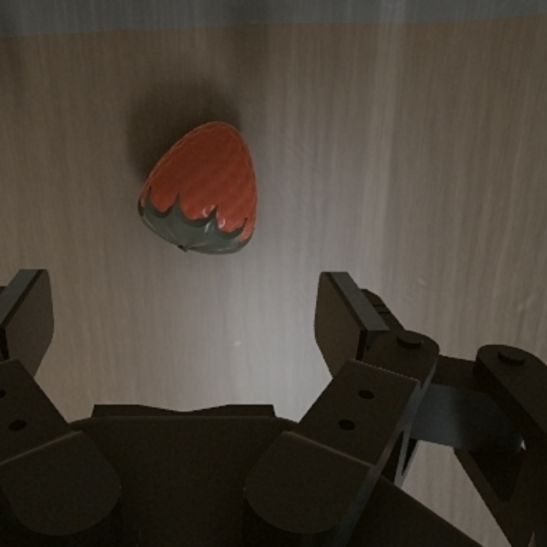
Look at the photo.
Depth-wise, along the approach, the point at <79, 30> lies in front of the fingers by 7.4 centimeters.
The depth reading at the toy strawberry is 17.9 centimeters.
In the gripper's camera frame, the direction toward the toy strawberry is up.
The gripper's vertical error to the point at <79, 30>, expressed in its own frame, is 7.3 centimeters up.
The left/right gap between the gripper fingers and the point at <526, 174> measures 14.2 centimeters to the right.
